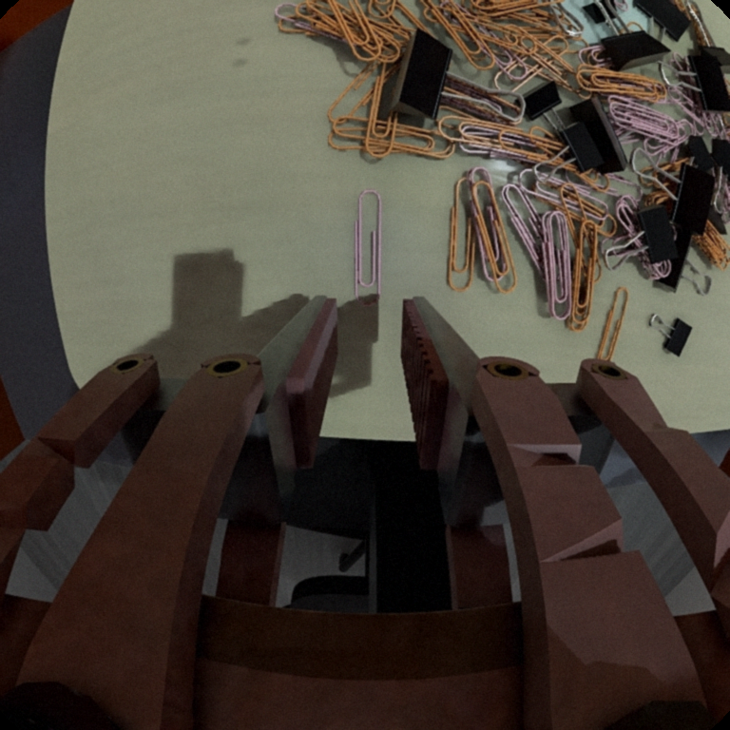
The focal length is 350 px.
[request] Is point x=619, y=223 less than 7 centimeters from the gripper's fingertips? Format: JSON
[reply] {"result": false}
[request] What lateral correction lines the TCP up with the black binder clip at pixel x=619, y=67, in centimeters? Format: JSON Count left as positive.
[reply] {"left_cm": -11.1}
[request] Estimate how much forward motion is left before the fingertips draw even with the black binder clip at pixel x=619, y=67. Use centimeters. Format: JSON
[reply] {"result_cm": 2.8}
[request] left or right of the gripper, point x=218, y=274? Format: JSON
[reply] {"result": "left"}
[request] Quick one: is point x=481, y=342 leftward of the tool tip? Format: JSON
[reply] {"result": false}
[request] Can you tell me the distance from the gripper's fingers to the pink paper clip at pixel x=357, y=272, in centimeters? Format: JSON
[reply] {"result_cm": 3.7}
